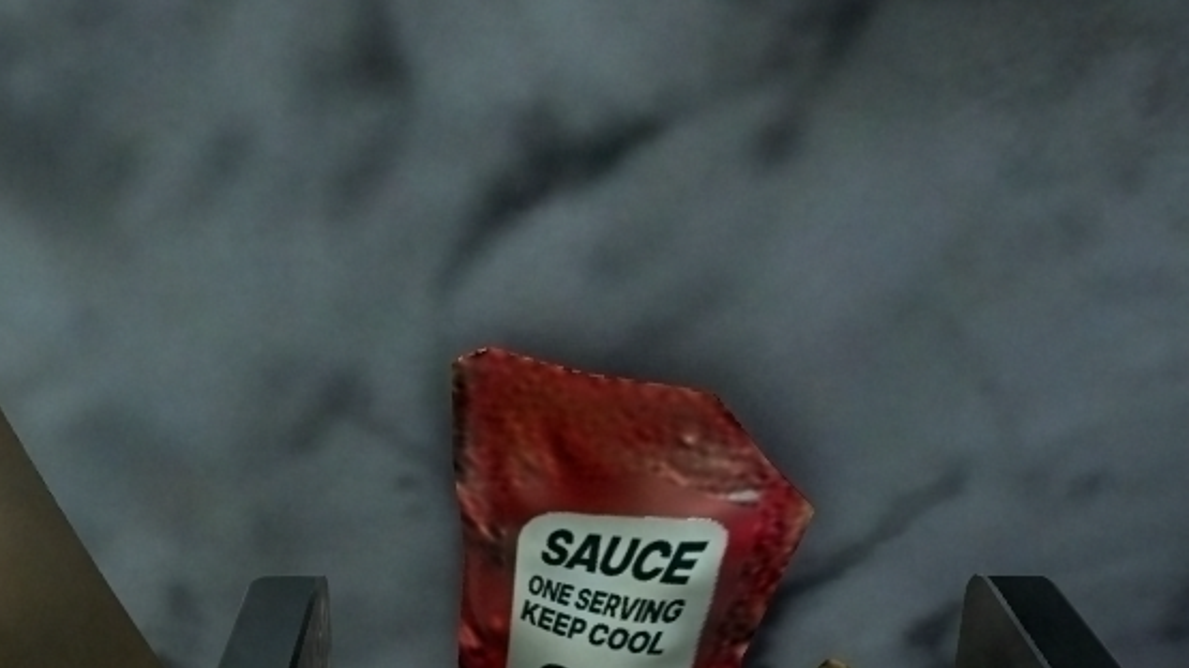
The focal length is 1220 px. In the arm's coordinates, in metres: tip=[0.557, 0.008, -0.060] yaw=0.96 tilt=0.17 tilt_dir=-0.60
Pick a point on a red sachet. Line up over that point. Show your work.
Red sachet: at (637, 510)
Where the gripper would land: (617, 504)
Offset right in the image ≈ 0.002 m
Offset up in the image ≈ -0.001 m
Image right, in the arm's axes = (cos(yaw), sin(yaw)) = (cos(0.96), sin(0.96)) = (0.574, 0.819)
Image up, in the arm's axes = (-sin(yaw), cos(yaw)) = (-0.819, 0.574)
Move = offset right × image right + offset up × image up = 0.002 × (0.574, 0.819) + (-0.001) × (-0.819, 0.574) = (0.002, 0.001) m
Target = tip + move = (0.557, 0.008) + (0.002, 0.001) = (0.559, 0.009) m
Length of the move = √(0.002² + 0.001²) = 0.002 m
Already lined up (within 0.02 m)? 0.002 < 0.02, so yes
